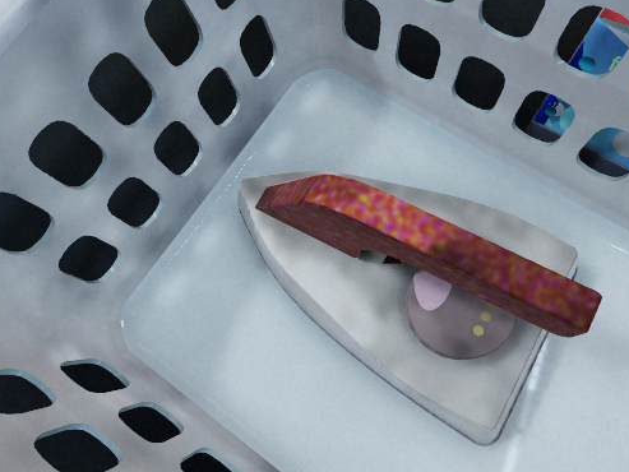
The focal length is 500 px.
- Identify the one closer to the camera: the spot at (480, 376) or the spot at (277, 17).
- The spot at (480, 376).
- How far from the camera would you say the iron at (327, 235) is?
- Roughly 6.3 inches.
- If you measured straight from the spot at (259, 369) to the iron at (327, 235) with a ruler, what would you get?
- Roughly 2.6 inches.
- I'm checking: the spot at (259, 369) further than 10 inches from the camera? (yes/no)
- No.
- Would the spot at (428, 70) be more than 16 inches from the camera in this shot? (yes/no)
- No.
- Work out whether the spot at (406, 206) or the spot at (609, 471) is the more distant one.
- The spot at (609, 471).
